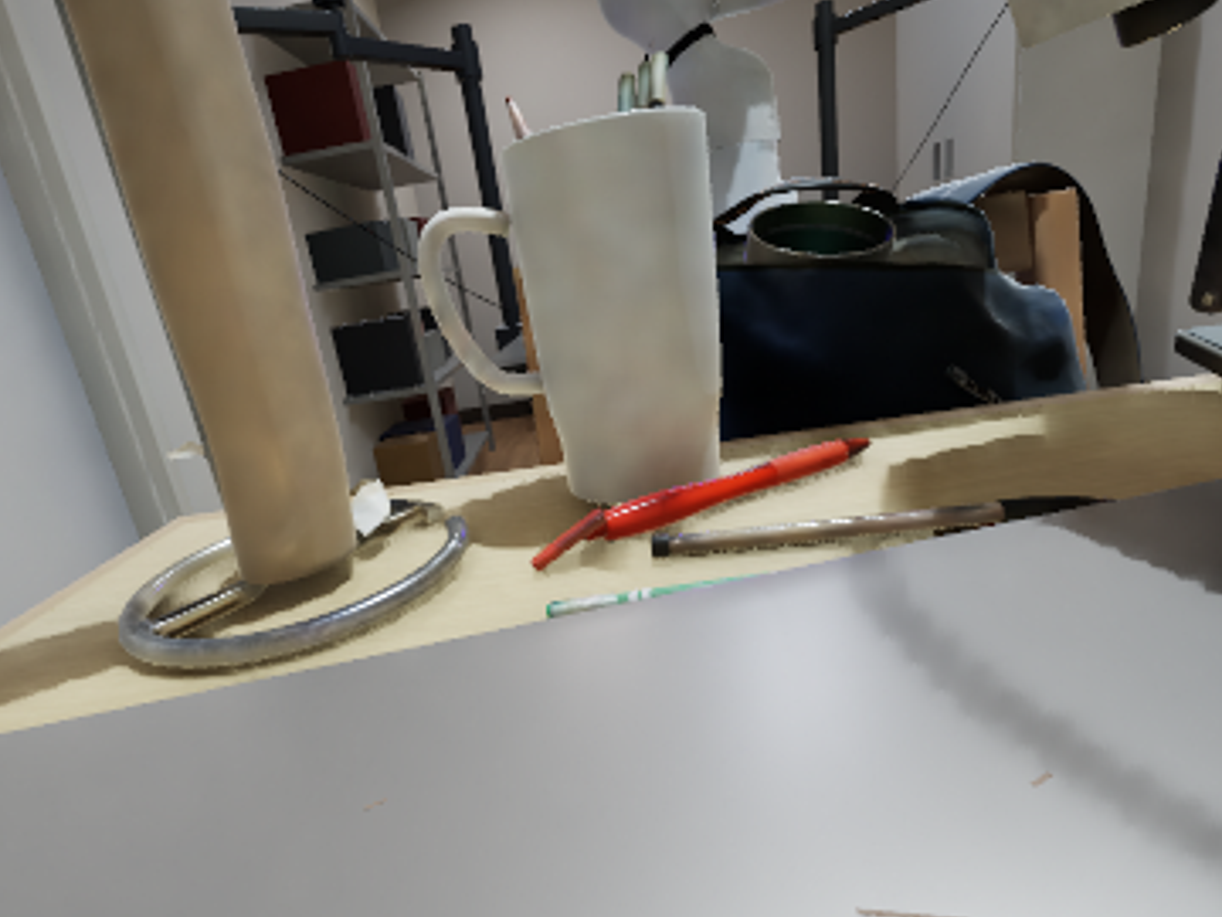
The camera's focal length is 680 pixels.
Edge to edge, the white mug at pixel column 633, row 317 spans 0.120m.
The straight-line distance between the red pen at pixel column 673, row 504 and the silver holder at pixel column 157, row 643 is 0.185m.
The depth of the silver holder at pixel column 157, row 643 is 0.220m.
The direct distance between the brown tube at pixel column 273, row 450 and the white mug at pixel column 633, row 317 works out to 0.142m.
